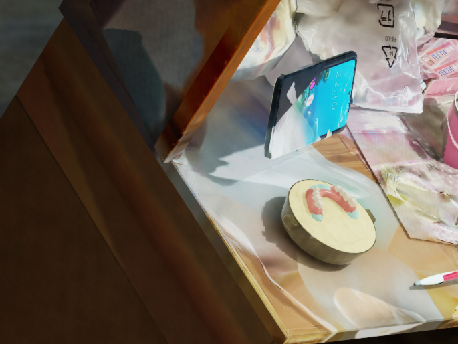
the smartphone located at (315, 113) depth value ... 2.32 m
object width the round denture model located at (311, 213) ... 0.09 m
